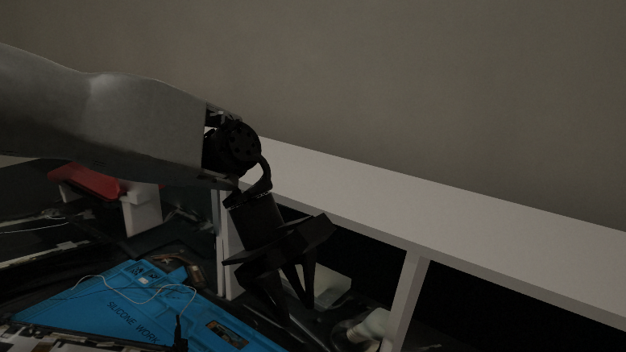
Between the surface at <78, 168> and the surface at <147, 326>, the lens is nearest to the surface at <147, 326>.
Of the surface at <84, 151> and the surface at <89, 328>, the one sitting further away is the surface at <89, 328>.
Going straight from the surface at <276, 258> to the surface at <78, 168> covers seven hundred eighty-one millimetres.
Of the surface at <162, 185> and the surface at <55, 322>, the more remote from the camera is the surface at <162, 185>.
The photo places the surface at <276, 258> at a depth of four hundred forty-three millimetres.
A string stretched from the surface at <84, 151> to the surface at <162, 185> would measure five hundred ninety-two millimetres.
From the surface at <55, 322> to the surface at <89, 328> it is sixty-two millimetres.
